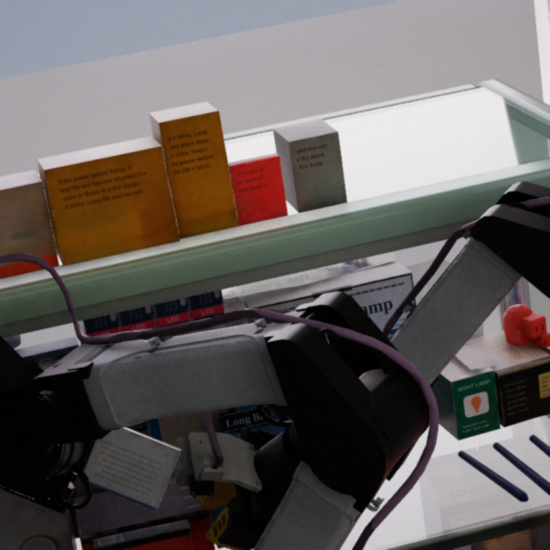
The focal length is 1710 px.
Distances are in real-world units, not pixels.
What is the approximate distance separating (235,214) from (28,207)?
7.44 inches

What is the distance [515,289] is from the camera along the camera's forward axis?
6.666ft

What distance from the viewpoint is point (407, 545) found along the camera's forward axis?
67.76 inches

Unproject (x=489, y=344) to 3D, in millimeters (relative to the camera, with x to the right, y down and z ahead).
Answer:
(249, 81, 1992)

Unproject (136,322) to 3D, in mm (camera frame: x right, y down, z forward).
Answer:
(-149, 51, 1841)

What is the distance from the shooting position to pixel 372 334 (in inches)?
48.83

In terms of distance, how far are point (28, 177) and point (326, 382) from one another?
473mm

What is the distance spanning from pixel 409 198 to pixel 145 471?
0.35 metres

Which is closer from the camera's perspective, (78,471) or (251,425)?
(78,471)

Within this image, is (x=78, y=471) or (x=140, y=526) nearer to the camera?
(x=78, y=471)

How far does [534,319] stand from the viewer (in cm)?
194.9

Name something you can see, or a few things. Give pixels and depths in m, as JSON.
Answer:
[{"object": "red packet", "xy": [262, 187], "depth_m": 1.573}, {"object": "red plastic fitting", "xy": [519, 324], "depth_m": 1.959}, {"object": "orange box", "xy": [85, 220], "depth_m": 1.530}]

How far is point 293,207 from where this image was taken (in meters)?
1.61

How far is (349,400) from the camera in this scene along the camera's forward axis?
1178 millimetres

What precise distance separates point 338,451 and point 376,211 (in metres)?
0.42

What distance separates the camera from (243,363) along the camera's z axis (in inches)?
48.39

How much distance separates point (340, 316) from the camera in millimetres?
1249

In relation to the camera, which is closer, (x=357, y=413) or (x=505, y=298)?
(x=357, y=413)
